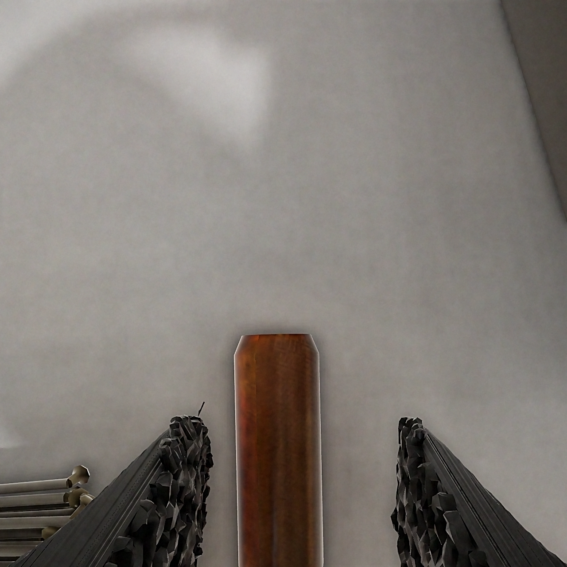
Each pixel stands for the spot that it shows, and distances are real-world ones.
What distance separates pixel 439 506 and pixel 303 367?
4.6 cm

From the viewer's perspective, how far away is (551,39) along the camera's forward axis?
0.386ft

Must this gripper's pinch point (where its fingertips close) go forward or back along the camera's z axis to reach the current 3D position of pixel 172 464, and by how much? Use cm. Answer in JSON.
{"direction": "back", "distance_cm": 2.1}

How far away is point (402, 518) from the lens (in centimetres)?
9.1

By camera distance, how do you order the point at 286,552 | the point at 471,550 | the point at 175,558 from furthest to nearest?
1. the point at 286,552
2. the point at 175,558
3. the point at 471,550

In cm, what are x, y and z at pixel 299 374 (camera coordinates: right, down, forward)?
(0.3, 1.8, 11.1)

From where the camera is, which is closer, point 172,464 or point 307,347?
point 172,464

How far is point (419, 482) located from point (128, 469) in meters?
0.041

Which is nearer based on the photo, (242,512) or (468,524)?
(468,524)

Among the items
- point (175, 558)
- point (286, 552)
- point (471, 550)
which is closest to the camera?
point (471, 550)

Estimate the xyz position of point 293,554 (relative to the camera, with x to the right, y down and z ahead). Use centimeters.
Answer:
(0.2, 5.1, 10.6)

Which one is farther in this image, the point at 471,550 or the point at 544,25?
the point at 544,25

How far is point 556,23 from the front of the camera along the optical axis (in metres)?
0.114

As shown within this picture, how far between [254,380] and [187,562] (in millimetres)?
35

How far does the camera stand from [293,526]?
0.349ft

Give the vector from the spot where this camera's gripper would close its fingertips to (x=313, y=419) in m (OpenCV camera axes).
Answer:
(0.003, -0.002, 0.014)

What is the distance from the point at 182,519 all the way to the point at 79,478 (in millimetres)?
41

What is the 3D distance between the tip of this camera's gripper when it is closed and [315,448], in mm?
14

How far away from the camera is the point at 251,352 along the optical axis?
0.365 feet

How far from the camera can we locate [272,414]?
108 mm

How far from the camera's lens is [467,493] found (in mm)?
71

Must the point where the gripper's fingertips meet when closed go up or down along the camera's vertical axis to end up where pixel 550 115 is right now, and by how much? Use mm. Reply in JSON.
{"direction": "up", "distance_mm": 65}

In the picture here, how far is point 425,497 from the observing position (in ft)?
0.255

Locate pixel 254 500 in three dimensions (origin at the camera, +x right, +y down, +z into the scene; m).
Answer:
(-0.005, 0.041, 0.108)

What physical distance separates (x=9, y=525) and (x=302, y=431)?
0.191ft

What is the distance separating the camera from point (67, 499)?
111 millimetres
